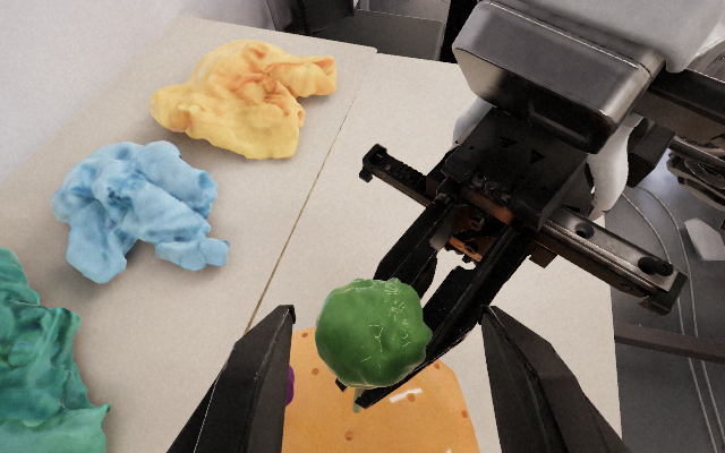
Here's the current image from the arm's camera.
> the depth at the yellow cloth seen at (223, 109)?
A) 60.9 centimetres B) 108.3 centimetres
A)
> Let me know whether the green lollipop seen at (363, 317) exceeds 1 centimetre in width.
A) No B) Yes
B)
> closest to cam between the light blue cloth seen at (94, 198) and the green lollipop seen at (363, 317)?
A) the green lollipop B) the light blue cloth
A)
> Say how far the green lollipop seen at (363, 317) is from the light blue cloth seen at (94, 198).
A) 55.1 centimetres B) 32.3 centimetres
A)
